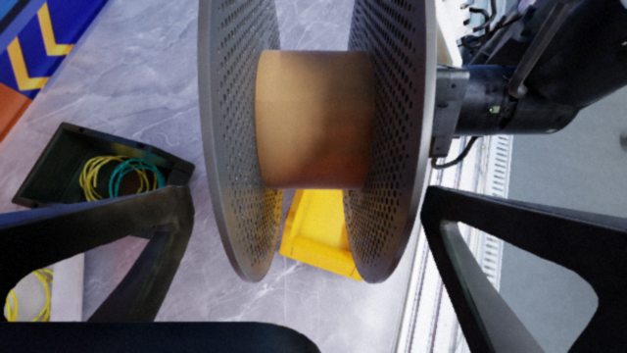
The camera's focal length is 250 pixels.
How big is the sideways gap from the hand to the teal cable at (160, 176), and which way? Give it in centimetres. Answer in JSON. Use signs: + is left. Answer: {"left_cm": 22.5}
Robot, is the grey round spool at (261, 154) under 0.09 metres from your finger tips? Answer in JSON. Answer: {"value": true}
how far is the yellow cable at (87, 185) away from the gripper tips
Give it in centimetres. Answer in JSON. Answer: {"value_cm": 39.9}
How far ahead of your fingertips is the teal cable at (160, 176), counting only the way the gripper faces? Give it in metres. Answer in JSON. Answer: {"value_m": 0.247}
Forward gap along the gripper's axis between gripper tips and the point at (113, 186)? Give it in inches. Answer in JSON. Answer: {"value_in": 10.7}
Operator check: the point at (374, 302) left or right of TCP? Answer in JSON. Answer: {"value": "right"}
